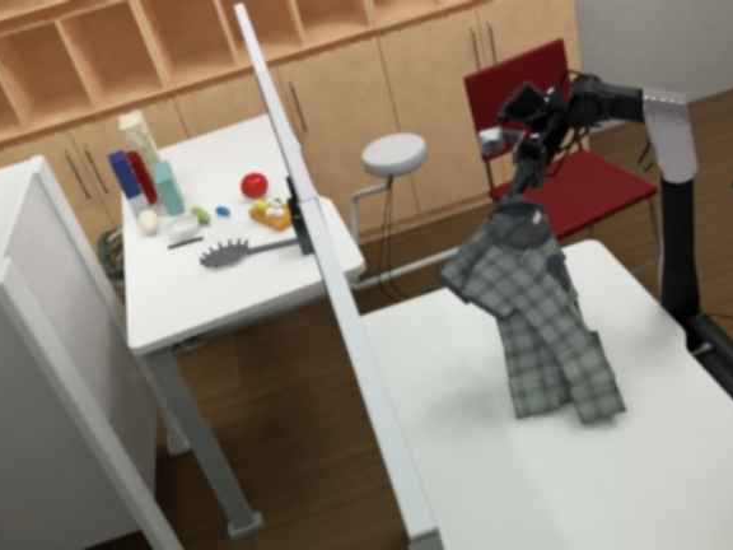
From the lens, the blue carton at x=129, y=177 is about two hundred forty-one centimetres away.
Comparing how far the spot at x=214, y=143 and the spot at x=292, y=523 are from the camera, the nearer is the spot at x=292, y=523.
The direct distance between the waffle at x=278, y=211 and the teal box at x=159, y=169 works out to forty-eight centimetres.
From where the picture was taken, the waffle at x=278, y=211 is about two hundred twenty-three centimetres away.
